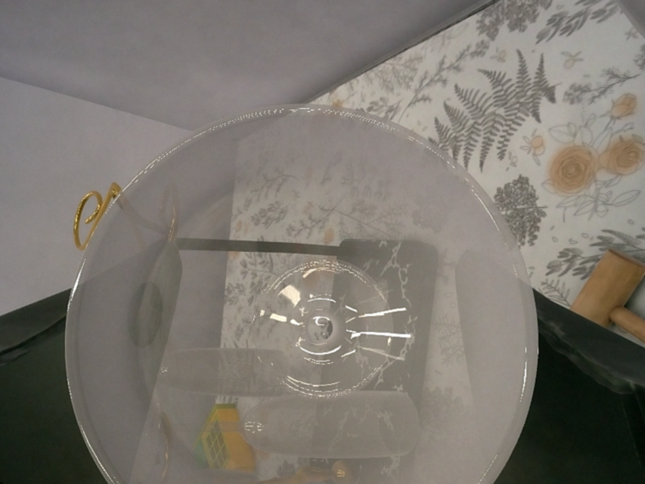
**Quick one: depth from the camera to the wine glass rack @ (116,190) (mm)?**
It's about 419 mm away.

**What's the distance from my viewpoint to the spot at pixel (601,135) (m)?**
Close to 0.428 m.

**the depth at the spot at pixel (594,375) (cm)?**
It's roughly 8.0 cm from the lens.

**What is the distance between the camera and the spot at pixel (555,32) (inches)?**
About 18.7 in from the camera.

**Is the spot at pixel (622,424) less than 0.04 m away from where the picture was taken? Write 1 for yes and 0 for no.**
0

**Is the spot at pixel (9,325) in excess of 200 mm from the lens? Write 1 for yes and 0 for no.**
0

